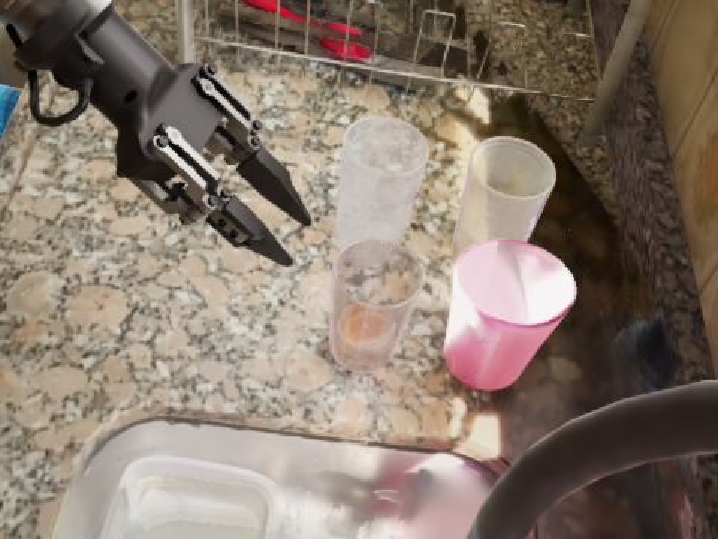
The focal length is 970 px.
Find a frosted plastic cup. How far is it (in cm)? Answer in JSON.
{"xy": [379, 154], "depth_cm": 78.2}
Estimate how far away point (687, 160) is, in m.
0.810
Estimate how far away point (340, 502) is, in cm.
78.5
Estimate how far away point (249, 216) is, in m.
0.587
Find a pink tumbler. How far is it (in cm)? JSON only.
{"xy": [512, 310], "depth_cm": 75.7}
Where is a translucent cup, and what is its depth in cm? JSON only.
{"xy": [501, 210], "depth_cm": 73.5}
